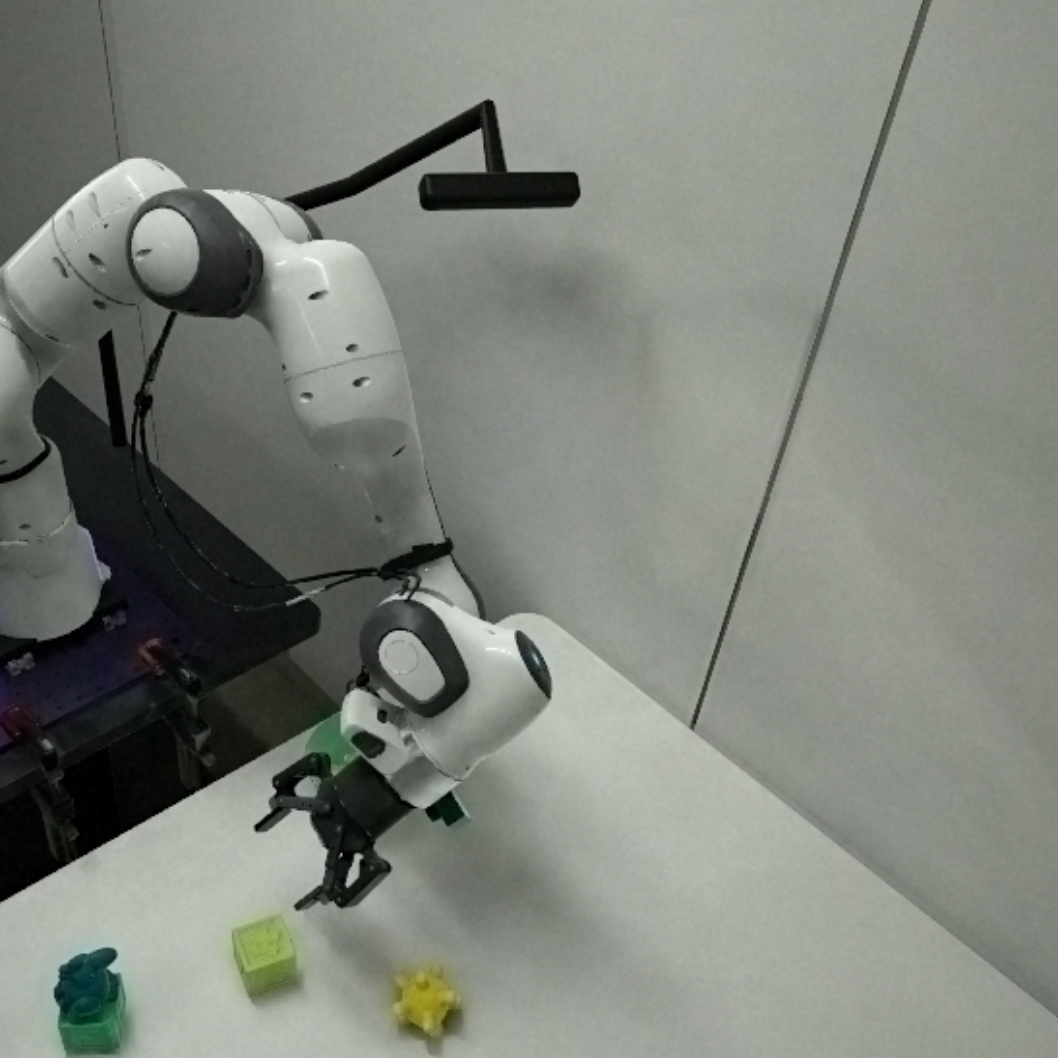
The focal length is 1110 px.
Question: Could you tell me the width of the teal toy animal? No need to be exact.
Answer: Around 6 cm.

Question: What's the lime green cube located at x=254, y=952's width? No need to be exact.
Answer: Around 6 cm.

